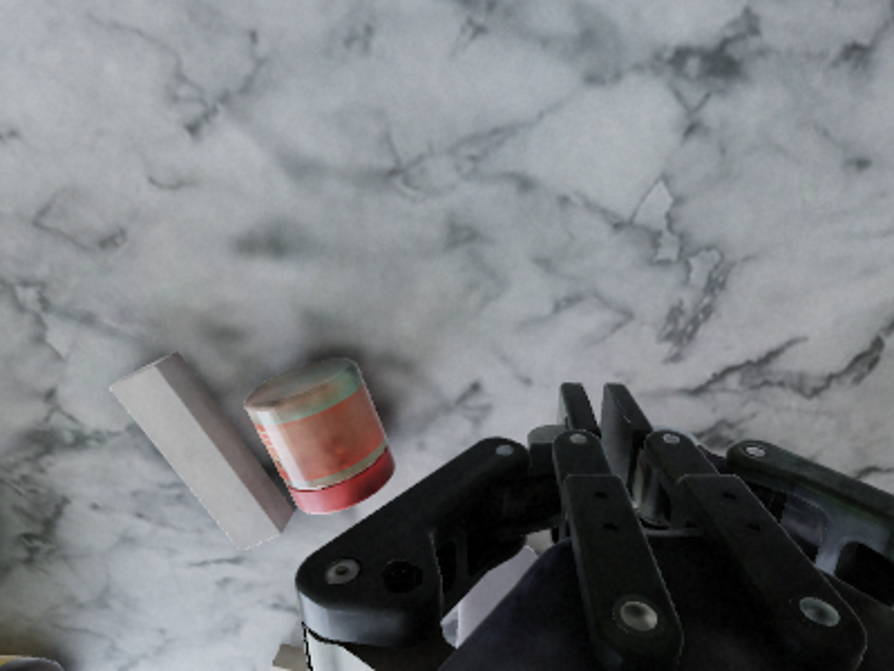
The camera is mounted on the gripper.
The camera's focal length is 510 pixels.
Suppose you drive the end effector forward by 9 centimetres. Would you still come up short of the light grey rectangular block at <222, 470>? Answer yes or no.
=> no
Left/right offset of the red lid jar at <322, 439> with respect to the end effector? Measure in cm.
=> Approximately 9.8 centimetres left.
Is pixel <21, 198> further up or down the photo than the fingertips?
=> In the photo, pixel <21, 198> appears further up.
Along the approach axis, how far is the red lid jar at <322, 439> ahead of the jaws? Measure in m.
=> Still 0.020 metres.
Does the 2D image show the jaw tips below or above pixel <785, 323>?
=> The jaw tips appear below pixel <785, 323> in the 2D image.
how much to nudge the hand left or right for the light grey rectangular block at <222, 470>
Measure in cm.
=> Something like 15.4 centimetres left.
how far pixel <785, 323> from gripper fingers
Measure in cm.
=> Around 12.3 centimetres to pixel <785, 323>.
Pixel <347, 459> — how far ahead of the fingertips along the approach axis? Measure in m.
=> Estimated 0.023 metres.
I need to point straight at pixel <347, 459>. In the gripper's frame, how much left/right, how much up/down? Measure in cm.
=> It's 9.0 centimetres left and 3.2 centimetres down.
